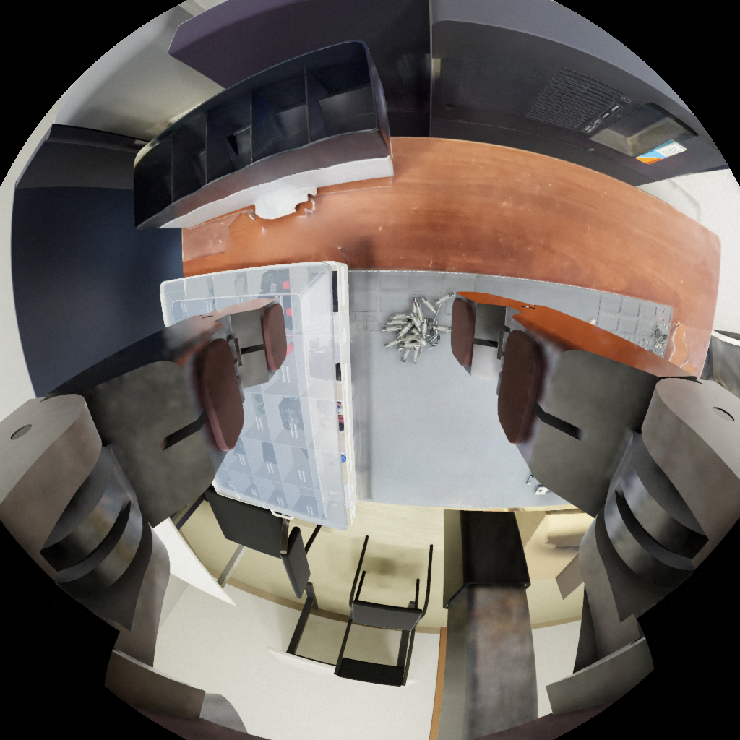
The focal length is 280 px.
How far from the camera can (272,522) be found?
908mm

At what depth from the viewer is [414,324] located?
273 millimetres

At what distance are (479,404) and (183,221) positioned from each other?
1.280ft

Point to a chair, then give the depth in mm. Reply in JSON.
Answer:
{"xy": [384, 618], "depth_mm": 1134}

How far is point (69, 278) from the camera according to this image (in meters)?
0.36

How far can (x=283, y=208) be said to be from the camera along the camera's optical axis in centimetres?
24.6

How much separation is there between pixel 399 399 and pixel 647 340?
1.048 ft

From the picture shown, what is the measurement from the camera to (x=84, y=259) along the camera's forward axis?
0.40 metres

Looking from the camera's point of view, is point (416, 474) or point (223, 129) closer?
point (223, 129)

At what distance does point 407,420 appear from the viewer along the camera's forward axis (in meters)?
0.32

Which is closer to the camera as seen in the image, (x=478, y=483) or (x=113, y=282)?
(x=478, y=483)

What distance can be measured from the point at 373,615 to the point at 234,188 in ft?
5.75

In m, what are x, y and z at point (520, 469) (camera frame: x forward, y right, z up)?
(0.315, 0.194, -0.128)

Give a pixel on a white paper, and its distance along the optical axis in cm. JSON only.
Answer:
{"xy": [267, 205], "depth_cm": 24.4}

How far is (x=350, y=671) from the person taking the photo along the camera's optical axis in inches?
37.46

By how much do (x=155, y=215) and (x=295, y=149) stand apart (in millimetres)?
158

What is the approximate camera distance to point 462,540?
47.9cm

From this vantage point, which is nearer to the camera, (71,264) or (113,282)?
(71,264)

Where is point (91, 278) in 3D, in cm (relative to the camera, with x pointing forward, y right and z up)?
(43.2, -68.4, 22.4)
